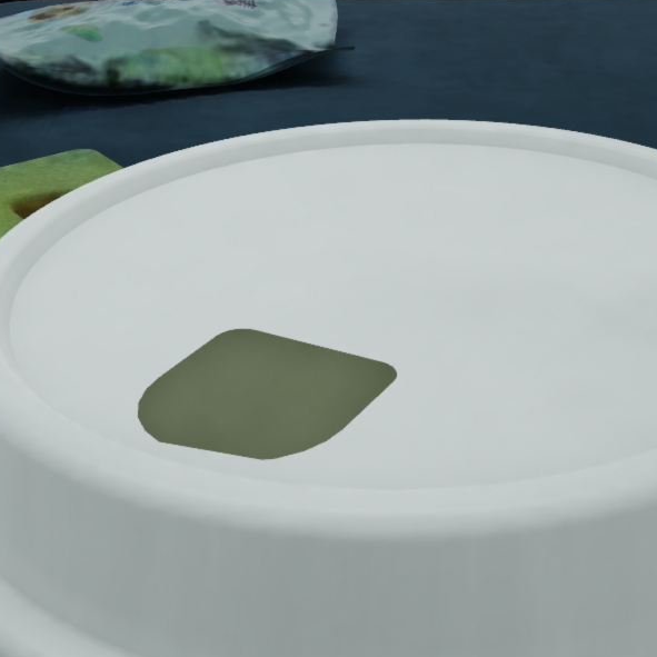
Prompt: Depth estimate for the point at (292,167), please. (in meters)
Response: It's about 0.122 m away.

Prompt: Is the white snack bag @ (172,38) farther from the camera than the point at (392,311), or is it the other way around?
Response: That would be the white snack bag @ (172,38).

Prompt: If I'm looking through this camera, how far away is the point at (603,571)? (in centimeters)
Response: The depth is 7.2 cm.

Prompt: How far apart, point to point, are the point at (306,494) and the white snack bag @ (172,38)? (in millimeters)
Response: 562 mm or so.

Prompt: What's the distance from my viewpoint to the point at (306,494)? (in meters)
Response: About 0.072 m from the camera.

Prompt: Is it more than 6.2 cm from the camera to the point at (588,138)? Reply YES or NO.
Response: YES.

